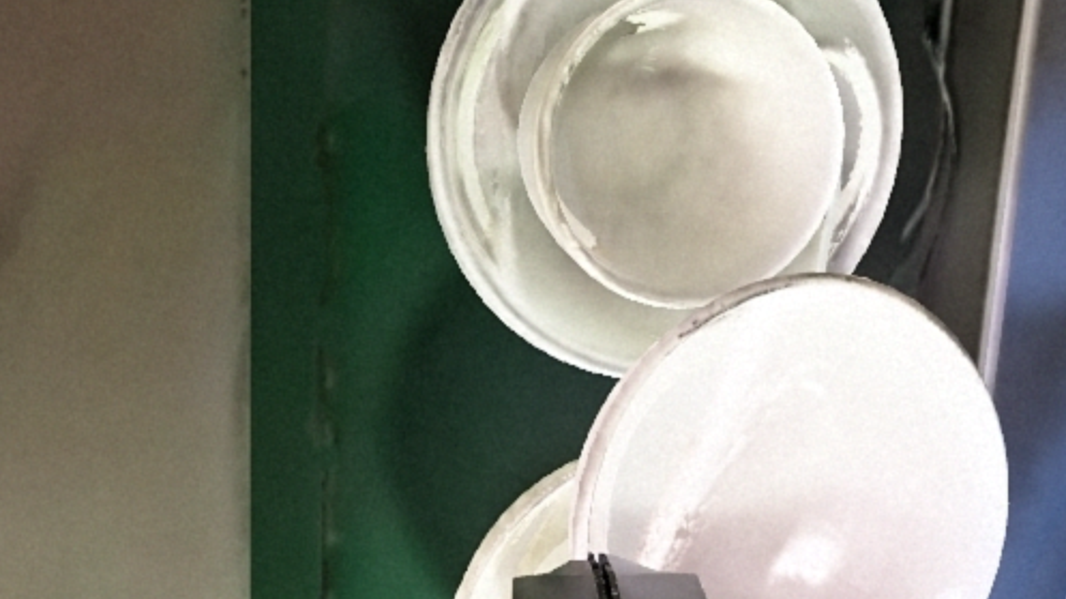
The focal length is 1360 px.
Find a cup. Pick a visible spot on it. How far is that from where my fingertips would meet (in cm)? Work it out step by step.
Where the fingertips would meet: pixel (594, 565), depth ≈ 23.6 cm
Cup: pixel (685, 185), depth ≈ 34.8 cm
Ahead = object depth - fingertip depth = 34.8 - 23.6 = 11.2 cm
Right of the fingertips ≈ 3.4 cm
Down from the fingertips ≈ -8.2 cm
Straight-line distance = √(ahead² + right² + down²) = √(11.2² + 3.4² + (-8.2)²) = 14.3 cm
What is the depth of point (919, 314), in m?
0.238
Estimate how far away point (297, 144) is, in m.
0.343
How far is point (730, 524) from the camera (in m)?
0.265
